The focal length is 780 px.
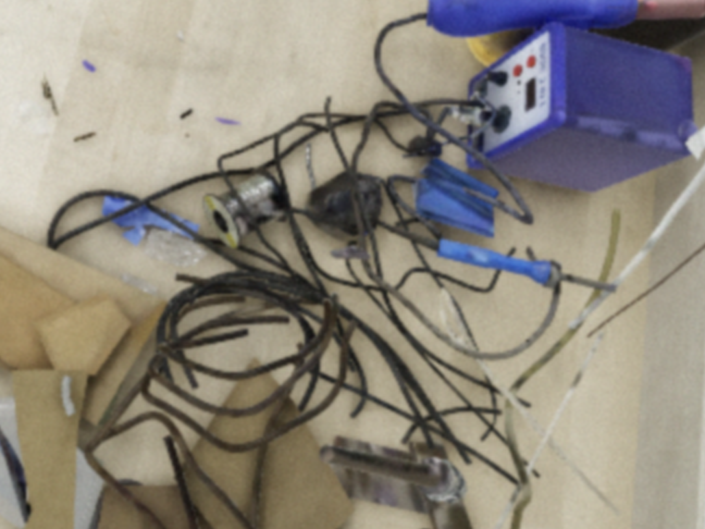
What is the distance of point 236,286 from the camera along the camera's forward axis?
0.672 meters

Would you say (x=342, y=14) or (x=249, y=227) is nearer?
(x=249, y=227)

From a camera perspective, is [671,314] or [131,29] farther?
[671,314]

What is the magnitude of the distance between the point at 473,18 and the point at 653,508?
1.611 feet

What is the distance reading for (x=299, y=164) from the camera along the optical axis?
2.433ft

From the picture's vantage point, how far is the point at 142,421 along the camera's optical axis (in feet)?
1.983

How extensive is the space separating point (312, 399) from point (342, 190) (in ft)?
0.638

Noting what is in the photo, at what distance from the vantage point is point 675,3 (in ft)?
2.463

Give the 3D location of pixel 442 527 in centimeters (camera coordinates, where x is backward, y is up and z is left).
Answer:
(-71.6, -23.3, -7.7)

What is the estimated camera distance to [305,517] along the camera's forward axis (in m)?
0.656

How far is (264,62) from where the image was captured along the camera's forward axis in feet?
2.452

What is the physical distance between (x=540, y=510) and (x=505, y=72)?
1.358 feet

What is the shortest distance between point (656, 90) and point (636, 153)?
0.187 ft

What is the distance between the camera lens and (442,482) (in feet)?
1.921

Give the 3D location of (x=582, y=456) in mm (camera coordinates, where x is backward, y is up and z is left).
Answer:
(-808, -186, -218)

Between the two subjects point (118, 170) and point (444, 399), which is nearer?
point (118, 170)

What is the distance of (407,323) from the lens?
757 millimetres
